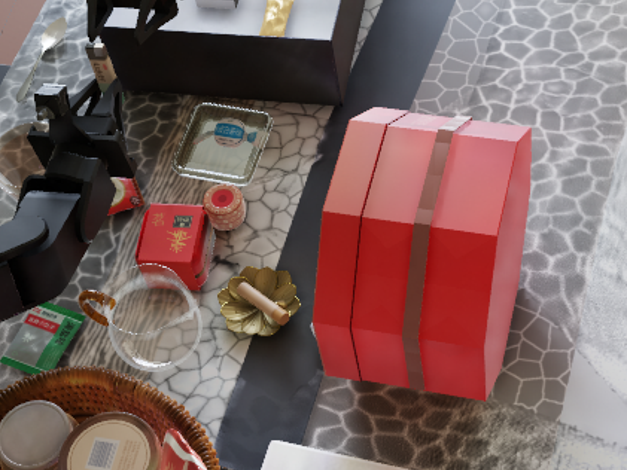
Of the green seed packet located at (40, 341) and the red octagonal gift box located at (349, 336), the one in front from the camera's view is the red octagonal gift box.
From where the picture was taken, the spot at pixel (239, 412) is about 5 feet away.
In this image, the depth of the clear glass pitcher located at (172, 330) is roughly 5 feet.
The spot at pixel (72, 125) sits 5 feet from the camera.
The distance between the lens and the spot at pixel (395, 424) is 5 feet.
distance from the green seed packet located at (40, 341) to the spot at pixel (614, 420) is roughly 2 feet
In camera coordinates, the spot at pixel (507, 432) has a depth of 5 feet.
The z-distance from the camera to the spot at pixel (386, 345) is 4 feet.
